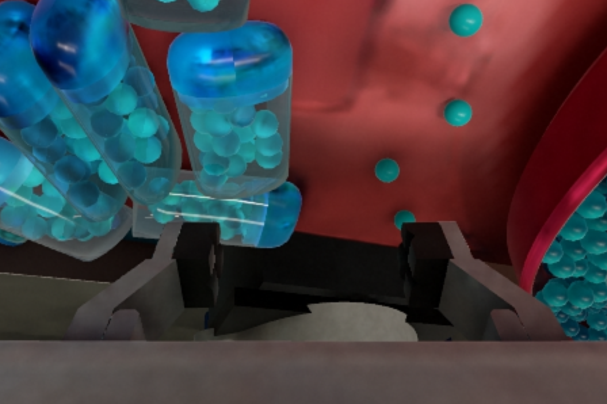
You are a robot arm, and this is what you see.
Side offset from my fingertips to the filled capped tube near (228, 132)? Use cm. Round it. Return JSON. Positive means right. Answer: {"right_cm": -3}
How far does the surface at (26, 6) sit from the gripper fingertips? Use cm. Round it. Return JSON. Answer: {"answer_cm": 10}
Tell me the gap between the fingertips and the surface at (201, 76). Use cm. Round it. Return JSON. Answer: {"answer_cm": 6}
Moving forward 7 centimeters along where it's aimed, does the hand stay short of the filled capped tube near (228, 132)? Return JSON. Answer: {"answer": false}
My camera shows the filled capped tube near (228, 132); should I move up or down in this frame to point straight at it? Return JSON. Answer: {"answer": "up"}
